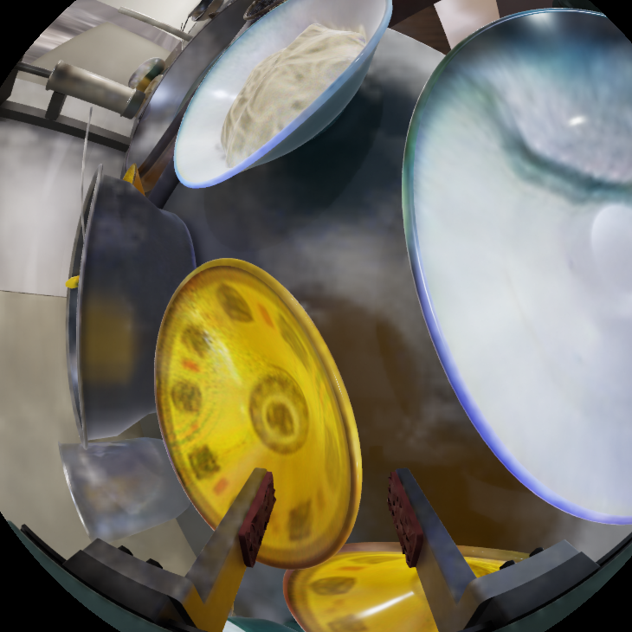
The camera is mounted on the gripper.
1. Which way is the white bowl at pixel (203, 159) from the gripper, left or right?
left
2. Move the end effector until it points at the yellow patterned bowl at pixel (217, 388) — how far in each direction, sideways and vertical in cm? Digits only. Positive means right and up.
-9.8, +1.1
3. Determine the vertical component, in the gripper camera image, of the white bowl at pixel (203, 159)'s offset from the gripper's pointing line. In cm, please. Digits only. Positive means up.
+21.8
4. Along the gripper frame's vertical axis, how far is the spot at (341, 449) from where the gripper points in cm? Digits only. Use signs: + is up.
+1.4
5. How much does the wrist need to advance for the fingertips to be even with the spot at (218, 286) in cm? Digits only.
6.7
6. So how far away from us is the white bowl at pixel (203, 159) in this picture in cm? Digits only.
21.2
